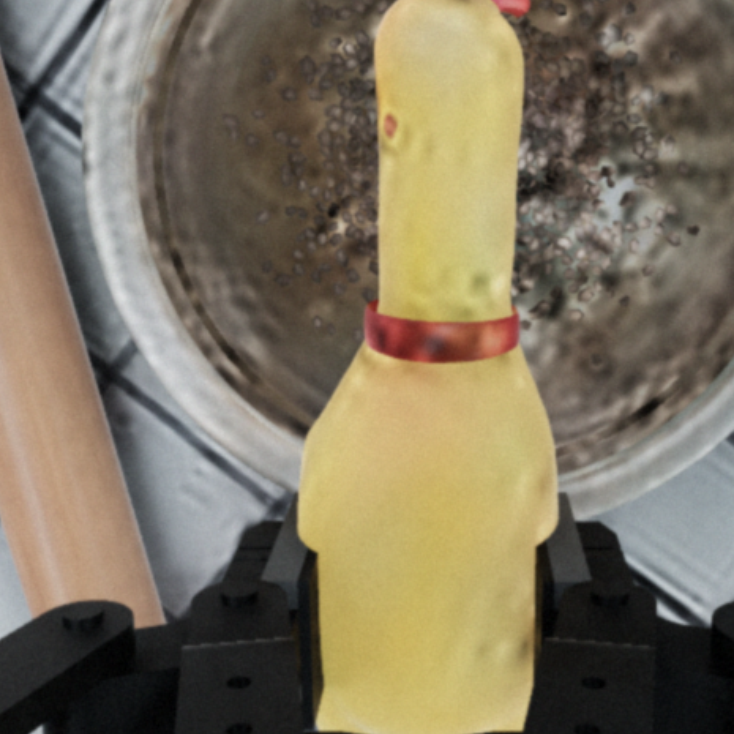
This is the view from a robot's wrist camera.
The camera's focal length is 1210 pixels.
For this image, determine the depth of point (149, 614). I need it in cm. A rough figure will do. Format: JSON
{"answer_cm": 26}

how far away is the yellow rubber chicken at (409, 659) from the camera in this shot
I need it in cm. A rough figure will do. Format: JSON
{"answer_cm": 17}

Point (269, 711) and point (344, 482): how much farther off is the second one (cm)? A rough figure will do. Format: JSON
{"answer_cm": 5}

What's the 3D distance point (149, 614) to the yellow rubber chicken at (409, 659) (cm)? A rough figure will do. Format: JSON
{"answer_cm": 11}

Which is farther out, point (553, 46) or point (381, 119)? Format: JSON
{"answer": "point (553, 46)"}

